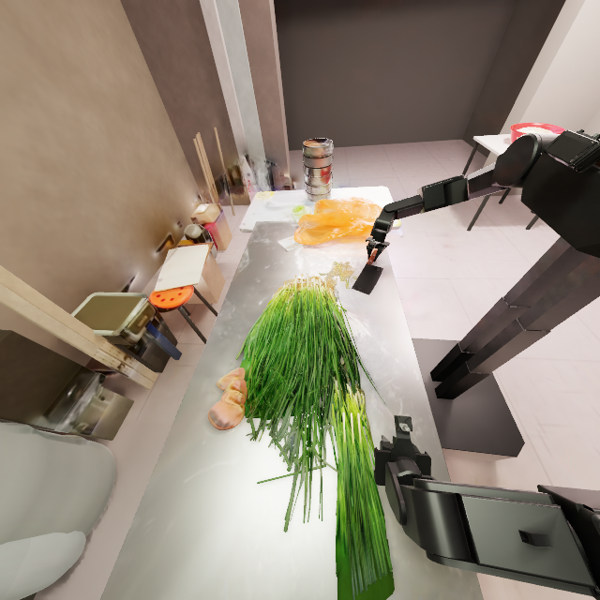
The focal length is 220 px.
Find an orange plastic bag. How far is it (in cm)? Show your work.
Position in the image: (346, 216)
Endpoints: (333, 198), (340, 237)
Size in the image = sqrt((340 - 333)^2 + (237 - 198)^2) = 40 px
Real size ≈ 22.4 cm
Depth = focal length * real size / size in the image = 220 * 22.4 / 40 = 123.2 cm
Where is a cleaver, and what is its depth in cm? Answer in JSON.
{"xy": [366, 277], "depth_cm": 102.8}
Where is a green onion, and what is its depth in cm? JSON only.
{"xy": [362, 457], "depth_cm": 57.2}
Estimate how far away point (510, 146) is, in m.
0.59
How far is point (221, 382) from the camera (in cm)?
74.7
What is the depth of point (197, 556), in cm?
50.2
